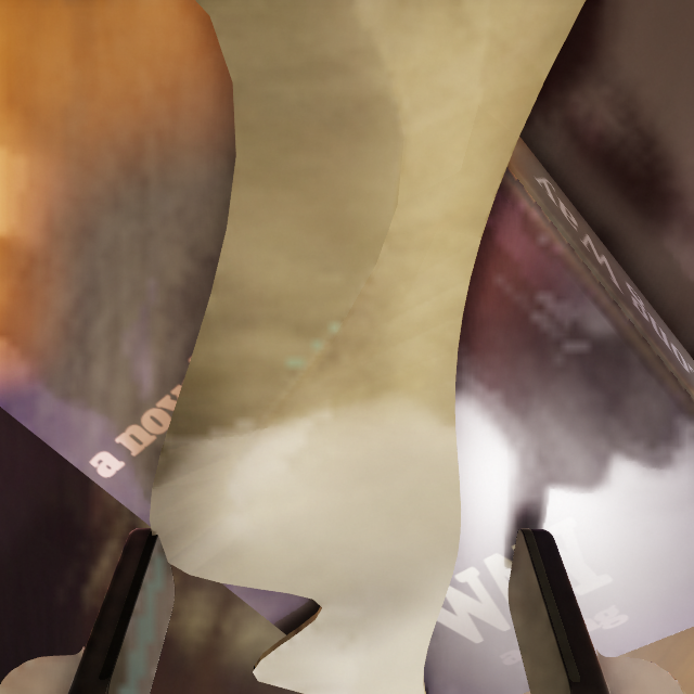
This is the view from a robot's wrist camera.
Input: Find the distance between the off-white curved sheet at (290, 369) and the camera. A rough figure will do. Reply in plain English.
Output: The off-white curved sheet at (290, 369) is at a depth of 10 cm.
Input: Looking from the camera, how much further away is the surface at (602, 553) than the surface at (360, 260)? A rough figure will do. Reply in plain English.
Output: The distance from the camera to the surface at (602, 553) exceeds that to the surface at (360, 260) by 5 cm.
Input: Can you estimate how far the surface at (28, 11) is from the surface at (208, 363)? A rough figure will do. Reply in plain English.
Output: In the real scene, the surface at (208, 363) and the surface at (28, 11) are separated by 6 cm, point to point.
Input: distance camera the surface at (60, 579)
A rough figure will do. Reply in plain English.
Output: In this image, the depth of the surface at (60, 579) is roughly 21 cm.
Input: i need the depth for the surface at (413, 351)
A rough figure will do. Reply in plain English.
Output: The estimated depth of the surface at (413, 351) from the camera is 11 cm.
